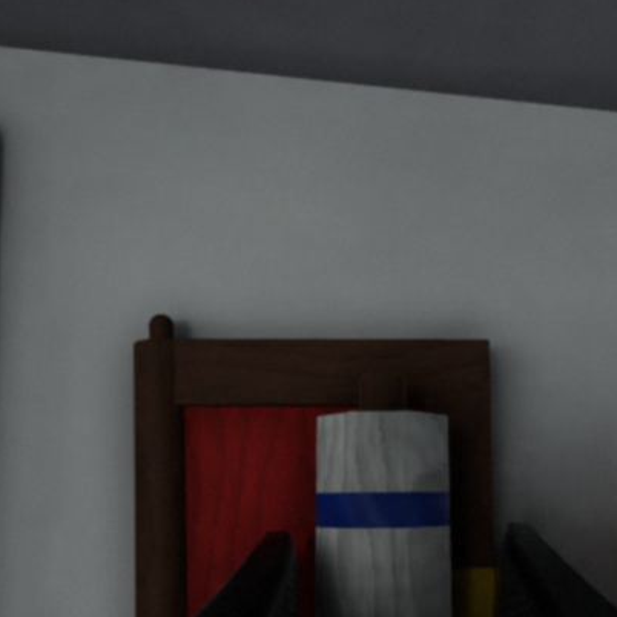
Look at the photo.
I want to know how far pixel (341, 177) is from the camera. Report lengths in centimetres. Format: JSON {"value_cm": 16.2}
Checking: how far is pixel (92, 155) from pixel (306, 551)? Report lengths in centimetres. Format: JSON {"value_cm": 10.2}
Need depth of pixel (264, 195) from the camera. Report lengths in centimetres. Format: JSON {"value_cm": 16.3}
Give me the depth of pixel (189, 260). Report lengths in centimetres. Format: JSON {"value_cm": 16.1}
